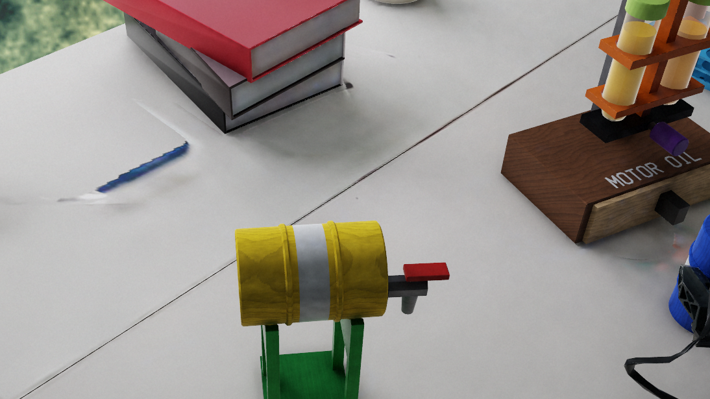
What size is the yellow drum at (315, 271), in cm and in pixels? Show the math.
Actual size ≈ 8.8 cm
Endpoints: (237, 277), (387, 267)
Size in the image = √((387 − 237)² + (277 − 267)²) = 150 px
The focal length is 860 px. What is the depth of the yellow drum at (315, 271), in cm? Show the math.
Depth = focal length × actual size / size in the image = 860 × 8.8 / 150 = 50.5 cm
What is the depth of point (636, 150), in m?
0.800
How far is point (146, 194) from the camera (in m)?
0.802
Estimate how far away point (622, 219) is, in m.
0.772
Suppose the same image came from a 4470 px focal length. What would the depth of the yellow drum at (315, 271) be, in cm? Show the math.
Depth = focal length × actual size / size in the image = 4470 × 8.8 / 150 = 262.2 cm
